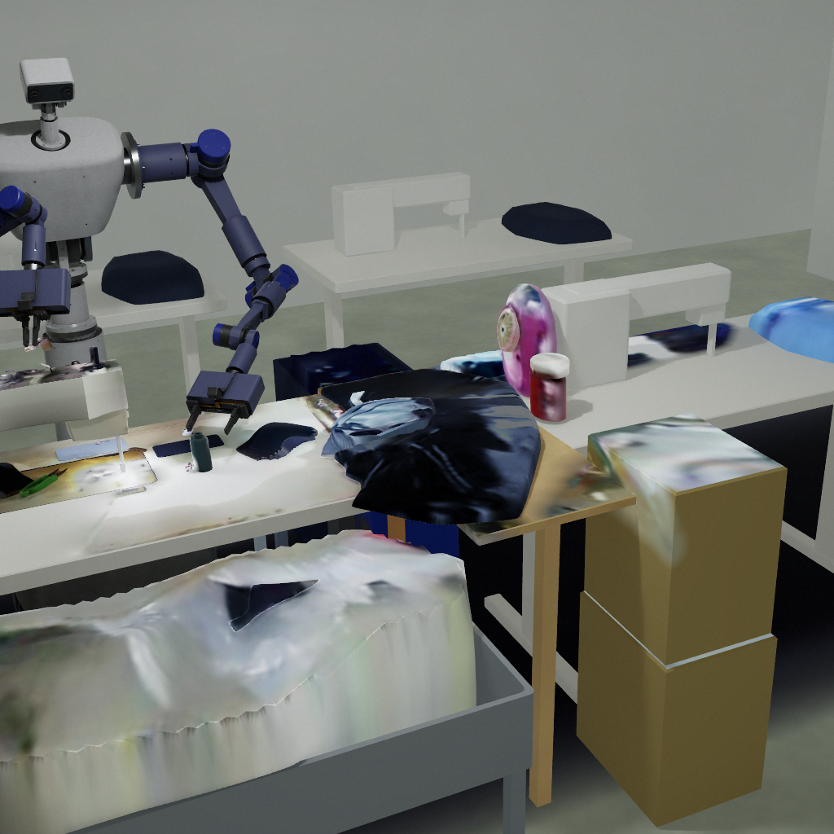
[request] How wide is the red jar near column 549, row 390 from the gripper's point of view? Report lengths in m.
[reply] About 0.08 m.
